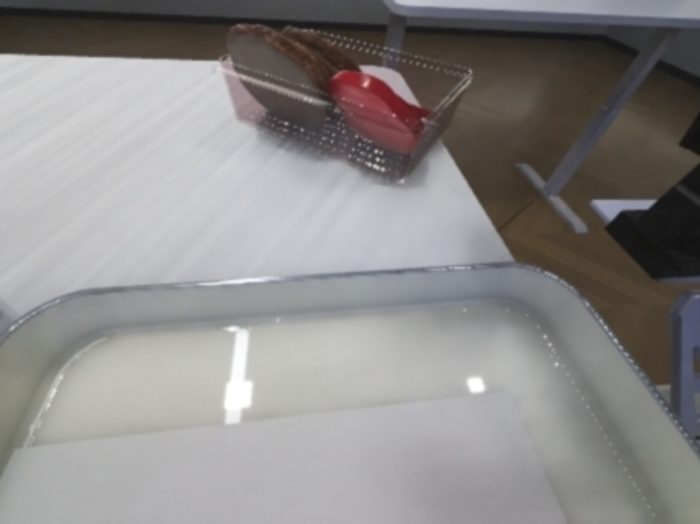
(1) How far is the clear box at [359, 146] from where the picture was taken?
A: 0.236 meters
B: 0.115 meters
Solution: A
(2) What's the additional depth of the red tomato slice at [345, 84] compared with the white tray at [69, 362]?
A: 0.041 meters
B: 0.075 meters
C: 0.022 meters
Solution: B
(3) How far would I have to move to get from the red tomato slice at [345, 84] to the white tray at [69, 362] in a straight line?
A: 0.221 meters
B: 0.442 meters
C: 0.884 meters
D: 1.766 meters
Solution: A
